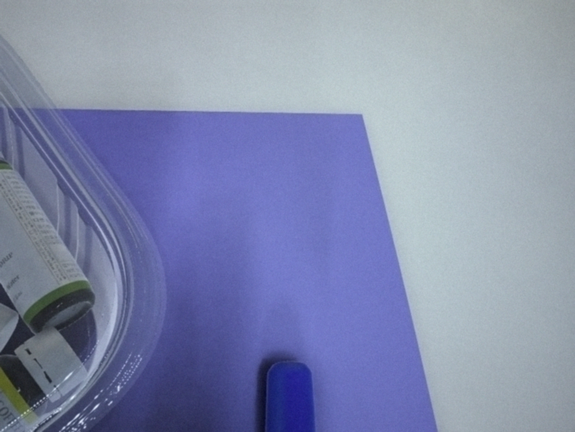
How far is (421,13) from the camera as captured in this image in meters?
0.330

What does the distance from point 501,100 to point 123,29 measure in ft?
0.657

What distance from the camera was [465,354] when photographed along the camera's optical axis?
245 millimetres

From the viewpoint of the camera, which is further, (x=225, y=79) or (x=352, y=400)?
(x=225, y=79)

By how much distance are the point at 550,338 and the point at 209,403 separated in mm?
154

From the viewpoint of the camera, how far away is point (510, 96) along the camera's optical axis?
1.043ft

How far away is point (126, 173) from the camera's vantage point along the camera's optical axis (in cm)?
24.2

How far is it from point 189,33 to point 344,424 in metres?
0.194

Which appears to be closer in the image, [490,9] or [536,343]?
[536,343]

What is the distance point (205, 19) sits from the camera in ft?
0.955

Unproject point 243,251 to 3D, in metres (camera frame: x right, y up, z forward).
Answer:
(-0.018, -0.015, 0.239)

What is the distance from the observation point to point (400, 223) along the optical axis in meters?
0.266

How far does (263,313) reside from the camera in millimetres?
230

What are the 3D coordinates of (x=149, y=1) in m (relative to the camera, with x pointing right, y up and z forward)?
(-0.069, 0.107, 0.288)

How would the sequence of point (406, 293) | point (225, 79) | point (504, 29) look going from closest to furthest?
point (406, 293) → point (225, 79) → point (504, 29)

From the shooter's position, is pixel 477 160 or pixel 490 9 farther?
pixel 490 9

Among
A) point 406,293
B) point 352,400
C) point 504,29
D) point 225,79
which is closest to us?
point 352,400

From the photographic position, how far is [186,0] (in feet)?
0.963

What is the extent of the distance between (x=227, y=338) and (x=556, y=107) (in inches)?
8.94

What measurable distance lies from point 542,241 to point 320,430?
0.478ft

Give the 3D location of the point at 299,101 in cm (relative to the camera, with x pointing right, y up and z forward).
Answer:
(0.6, 5.6, 28.2)

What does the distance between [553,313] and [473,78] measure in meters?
0.132

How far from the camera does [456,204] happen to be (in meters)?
0.278
